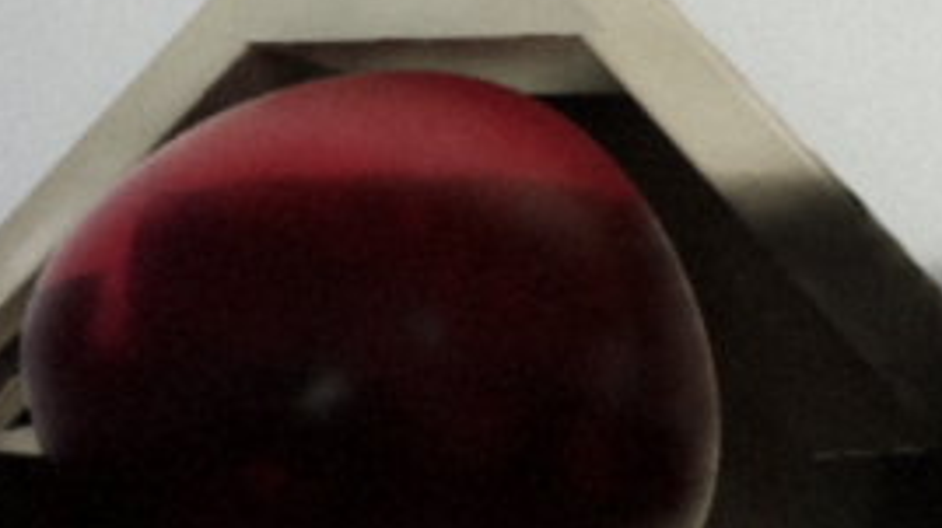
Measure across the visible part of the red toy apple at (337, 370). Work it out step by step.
Physical span ≈ 6.7 cm
Edges: (21, 370), (714, 370)
Apparent span = 714 − 21 = 693 px
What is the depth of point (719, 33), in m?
0.16
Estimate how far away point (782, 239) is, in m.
0.10
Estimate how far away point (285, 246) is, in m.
0.10
